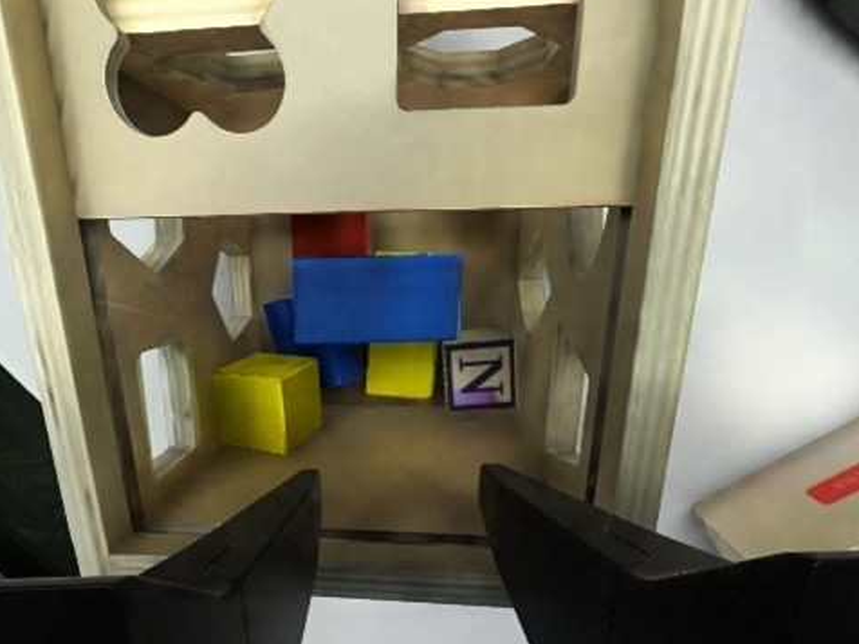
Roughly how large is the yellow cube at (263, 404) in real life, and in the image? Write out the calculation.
Physical span ≈ 4.0 cm
Endpoints: (217, 404), (321, 404)
Span in pixels = 321 − 217 = 104 px
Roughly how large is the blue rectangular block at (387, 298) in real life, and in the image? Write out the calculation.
Physical span ≈ 5.8 cm
Endpoints: (292, 300), (461, 297)
Span in pixels = √((461 − 292)² + (300 − 297)²) = 169 px
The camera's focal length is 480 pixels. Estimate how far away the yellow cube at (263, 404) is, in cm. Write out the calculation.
Depth = focal length × physical span / span in pixels = 480 × 4.0 / 104 = 18.5 cm
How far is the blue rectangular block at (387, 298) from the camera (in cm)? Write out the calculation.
Depth = focal length × physical span / span in pixels = 480 × 5.8 / 169 = 16.5 cm
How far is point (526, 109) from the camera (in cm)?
9.3
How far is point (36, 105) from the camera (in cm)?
9.6
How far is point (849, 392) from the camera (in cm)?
22.5
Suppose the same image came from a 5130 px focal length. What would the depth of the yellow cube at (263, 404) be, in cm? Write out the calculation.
Depth = focal length × physical span / span in pixels = 5130 × 4.0 / 104 = 197.3 cm
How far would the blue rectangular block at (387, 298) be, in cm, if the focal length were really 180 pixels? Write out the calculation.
Depth = focal length × physical span / span in pixels = 180 × 5.8 / 169 = 6.2 cm
